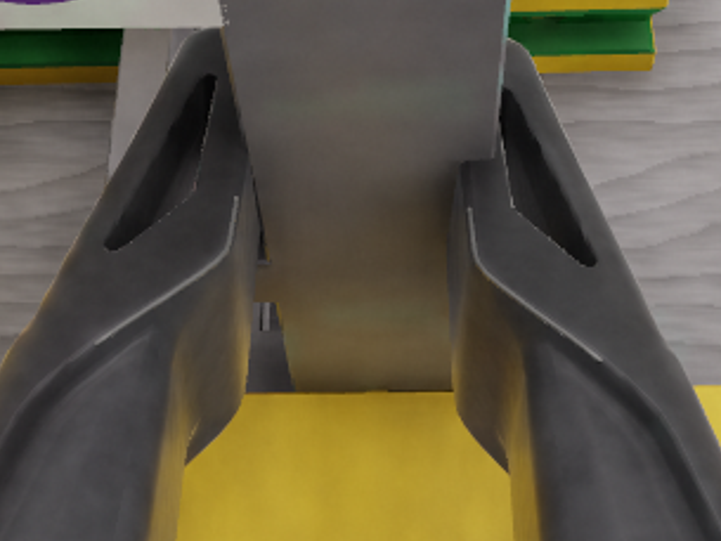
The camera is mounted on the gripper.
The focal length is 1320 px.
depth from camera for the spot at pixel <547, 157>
I'd say 8.5 cm.
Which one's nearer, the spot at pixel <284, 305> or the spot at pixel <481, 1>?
The spot at pixel <481, 1>, it seems.
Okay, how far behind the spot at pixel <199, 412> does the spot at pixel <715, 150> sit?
The spot at pixel <715, 150> sits 6.9 cm further back.
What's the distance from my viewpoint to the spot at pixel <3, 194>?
15.3 cm or so.
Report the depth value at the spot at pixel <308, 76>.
The camera is 7.6 cm from the spot at pixel <308, 76>.
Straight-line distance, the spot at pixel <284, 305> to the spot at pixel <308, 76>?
Close to 3.1 cm.
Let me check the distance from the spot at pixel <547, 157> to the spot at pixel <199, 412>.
It comes to 2.7 cm.
